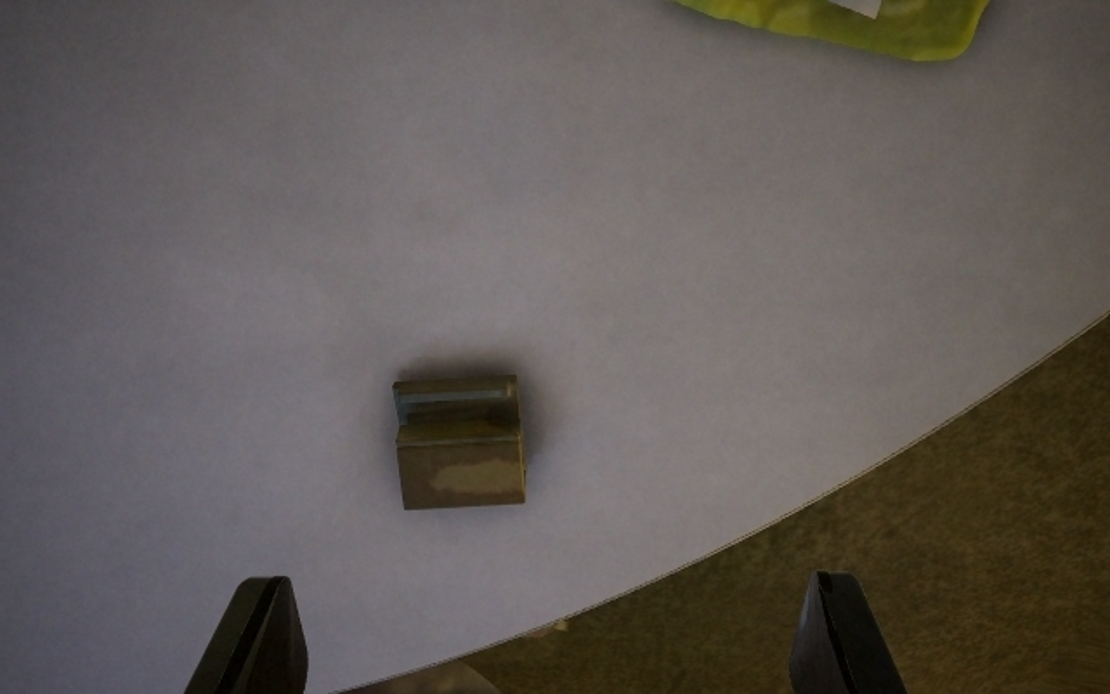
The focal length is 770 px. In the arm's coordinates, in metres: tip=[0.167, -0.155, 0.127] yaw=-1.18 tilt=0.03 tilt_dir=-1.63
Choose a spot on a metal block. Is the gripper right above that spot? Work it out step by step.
Metal block: pixel (486, 467)
Where the gripper would land: (540, 242)
Error right in the picture ≈ -0.019 m
Error up in the picture ≈ -0.075 m
Picture right, in the arm's axes = (cos(yaw), sin(yaw)) = (cos(-1.18), sin(-1.18)) = (0.381, -0.925)
Picture up, in the arm's axes = (-sin(yaw), cos(yaw)) = (0.925, 0.381)
Move = error right × picture right + error up × picture up = -0.019 × (0.381, -0.925) + (-0.075) × (0.925, 0.381) = (-0.077, -0.011) m
Goal = tip + move = (0.167, -0.155) + (-0.077, -0.011) = (0.090, -0.166) m
Distance to move = √((-0.077)² + (-0.011)²) = 0.078 m
Lined up (within 0.02 m)? 0.078 ≥ 0.02, so no
